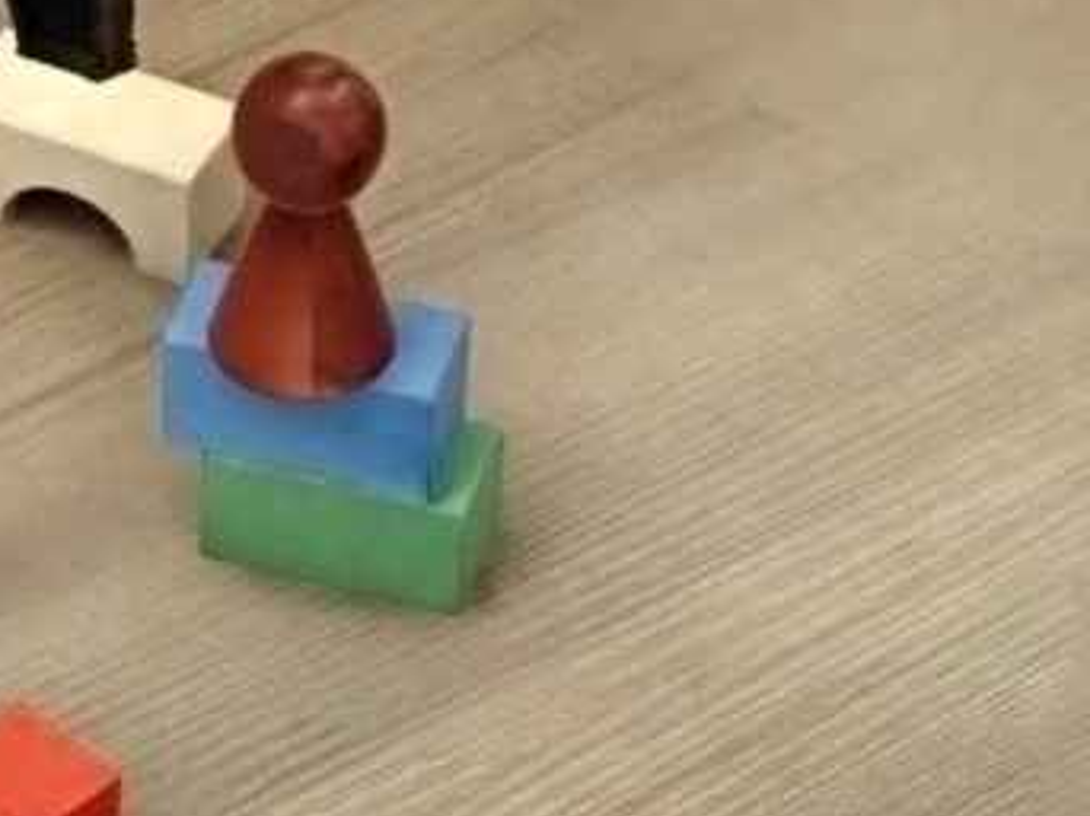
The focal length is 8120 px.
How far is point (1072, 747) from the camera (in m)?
1.657
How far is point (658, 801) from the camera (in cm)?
164.4
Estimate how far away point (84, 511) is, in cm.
170.9
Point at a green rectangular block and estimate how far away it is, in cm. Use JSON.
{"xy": [361, 521], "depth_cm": 167.6}
